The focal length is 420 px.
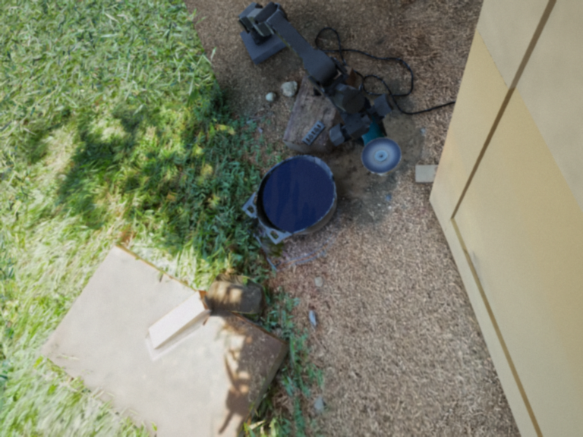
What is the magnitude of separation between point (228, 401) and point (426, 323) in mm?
546

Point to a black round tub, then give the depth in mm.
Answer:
(298, 199), 1217 mm

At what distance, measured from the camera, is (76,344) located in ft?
4.06

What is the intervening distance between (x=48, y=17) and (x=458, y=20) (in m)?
1.69

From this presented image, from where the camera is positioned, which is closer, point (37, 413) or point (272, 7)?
point (272, 7)

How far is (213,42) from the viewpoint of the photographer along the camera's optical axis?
1.60 m

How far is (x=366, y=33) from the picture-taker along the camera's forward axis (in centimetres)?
137.4

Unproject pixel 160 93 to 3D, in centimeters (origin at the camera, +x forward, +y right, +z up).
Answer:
(152.8, -47.5, 45.3)

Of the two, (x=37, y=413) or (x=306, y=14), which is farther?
(x=306, y=14)

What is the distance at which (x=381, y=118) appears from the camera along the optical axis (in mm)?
1093

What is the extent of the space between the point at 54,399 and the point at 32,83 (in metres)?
1.22

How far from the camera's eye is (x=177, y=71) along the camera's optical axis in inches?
62.02

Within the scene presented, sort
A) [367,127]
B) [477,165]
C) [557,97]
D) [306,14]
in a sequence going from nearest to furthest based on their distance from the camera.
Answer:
[557,97] → [477,165] → [367,127] → [306,14]

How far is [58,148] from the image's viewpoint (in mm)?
1573

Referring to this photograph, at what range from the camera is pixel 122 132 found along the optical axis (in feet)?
4.94

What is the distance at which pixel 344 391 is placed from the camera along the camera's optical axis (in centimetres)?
107.9

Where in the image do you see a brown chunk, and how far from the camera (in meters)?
(224, 291), 1.171 meters

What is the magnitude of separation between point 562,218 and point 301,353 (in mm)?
798

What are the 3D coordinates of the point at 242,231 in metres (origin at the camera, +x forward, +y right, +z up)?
(1.241, -0.144, -0.039)
